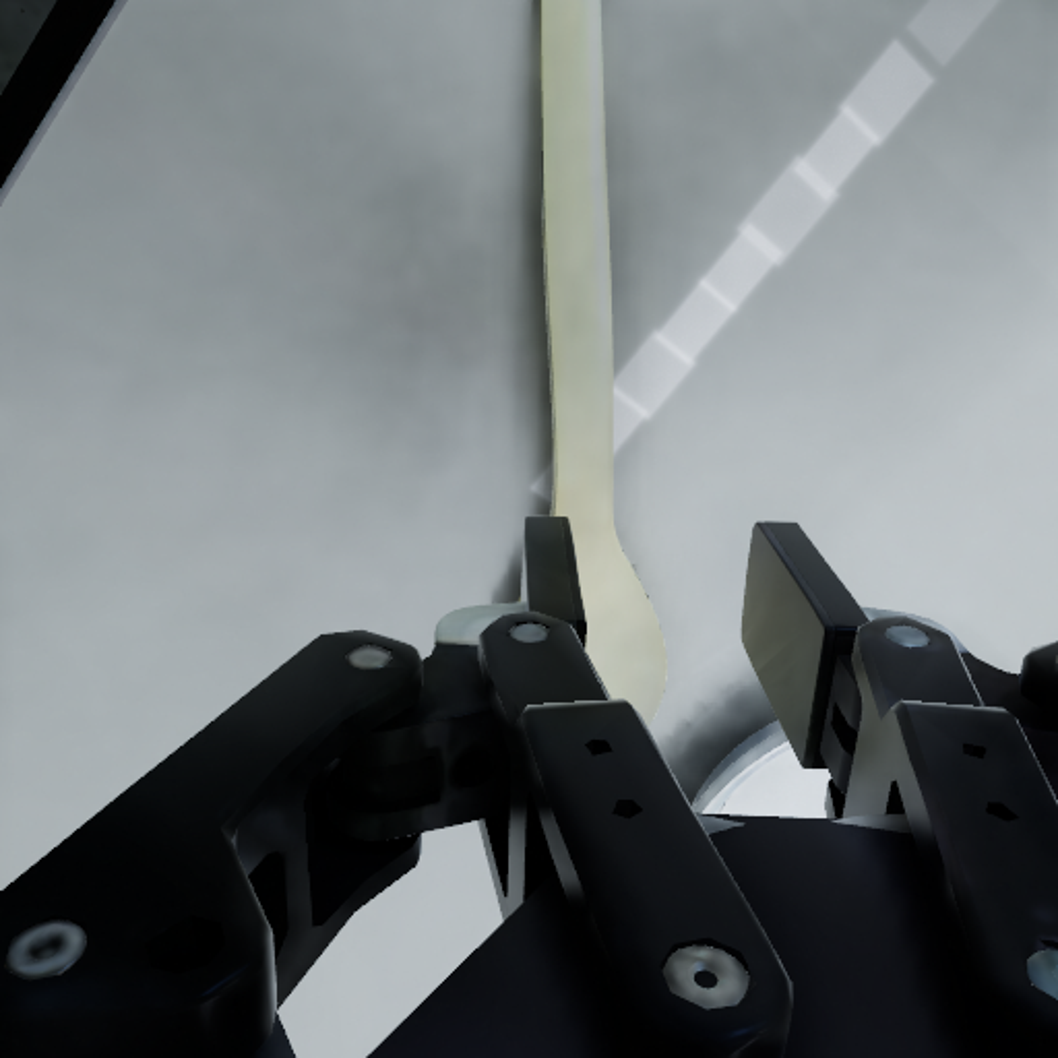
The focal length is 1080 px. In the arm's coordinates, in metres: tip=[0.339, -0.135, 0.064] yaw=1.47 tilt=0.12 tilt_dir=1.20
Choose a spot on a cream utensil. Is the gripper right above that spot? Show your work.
Cream utensil: at (627, 631)
Going straight down, the gripper lands at: (611, 493)
Gap right in the image ~ 0.007 m
Gap up in the image ~ -0.033 m
Image right, in the arm's axes = (cos(yaw), sin(yaw)) = (cos(1.47), sin(1.47)) = (0.101, 0.995)
Image up, in the arm's axes = (-sin(yaw), cos(yaw)) = (-0.995, 0.101)
Move = gap right * image right + gap up * image up = 0.007 * (0.101, 0.995) + (-0.033) * (-0.995, 0.101) = (0.034, 0.004) m
New position = tip + move = (0.339, -0.135) + (0.034, 0.004) = (0.373, -0.131) m
Length of the move = sqrt(0.034**2 + 0.004**2) = 0.034 m
Lined up (within 0.02 m)? 0.034 >= 0.02, so no
